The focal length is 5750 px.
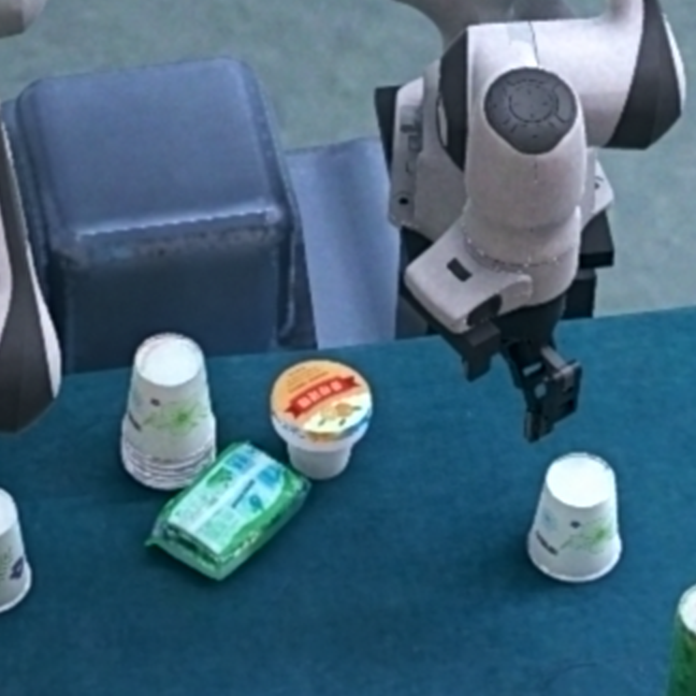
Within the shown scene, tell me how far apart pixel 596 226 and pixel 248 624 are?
49.4 centimetres

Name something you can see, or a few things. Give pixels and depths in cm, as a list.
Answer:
- green wet wipes pack [215,508]: 450.3 cm

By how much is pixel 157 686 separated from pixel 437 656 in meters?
0.218

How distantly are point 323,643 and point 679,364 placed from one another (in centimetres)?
41.1

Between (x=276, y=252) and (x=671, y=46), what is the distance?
57.8cm

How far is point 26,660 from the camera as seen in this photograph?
4445 millimetres

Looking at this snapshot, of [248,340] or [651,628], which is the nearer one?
[651,628]

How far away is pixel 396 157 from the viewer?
187.77 inches

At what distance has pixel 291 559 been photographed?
451.8 centimetres

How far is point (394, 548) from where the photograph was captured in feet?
14.855

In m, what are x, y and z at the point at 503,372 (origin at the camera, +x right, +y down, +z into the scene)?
(0.126, 0.020, 4.650)

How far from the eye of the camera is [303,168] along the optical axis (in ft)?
17.280

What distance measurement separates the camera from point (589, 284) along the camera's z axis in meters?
4.728

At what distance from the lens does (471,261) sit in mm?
4257

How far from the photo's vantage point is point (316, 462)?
4.551m

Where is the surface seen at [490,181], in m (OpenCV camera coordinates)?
(0.104, -0.121, 4.183)
